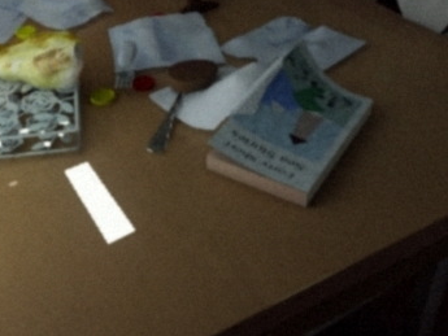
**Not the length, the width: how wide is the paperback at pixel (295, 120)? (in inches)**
4.5 in

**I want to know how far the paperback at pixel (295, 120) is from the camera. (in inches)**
28.0 in

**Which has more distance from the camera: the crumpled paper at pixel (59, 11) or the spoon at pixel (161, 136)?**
the crumpled paper

